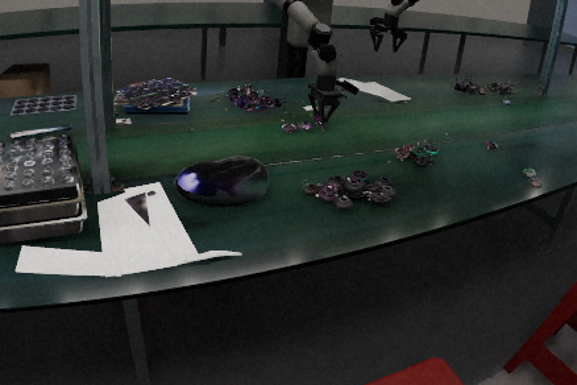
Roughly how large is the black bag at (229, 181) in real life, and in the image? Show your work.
Actual size: about 20.9 cm
Edges: (176, 191), (268, 175)
Apparent size = sqrt((268 - 176)^2 + (191 - 175)^2) = 93 px
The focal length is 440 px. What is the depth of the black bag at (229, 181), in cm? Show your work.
Distance = focal length * actual size / apparent size = 440 * 20.9 / 93 = 98.9 cm
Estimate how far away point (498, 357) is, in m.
1.36
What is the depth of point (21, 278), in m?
0.66
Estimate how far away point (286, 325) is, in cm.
153.9
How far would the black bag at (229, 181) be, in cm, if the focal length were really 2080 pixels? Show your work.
Distance = focal length * actual size / apparent size = 2080 * 20.9 / 93 = 467.4 cm
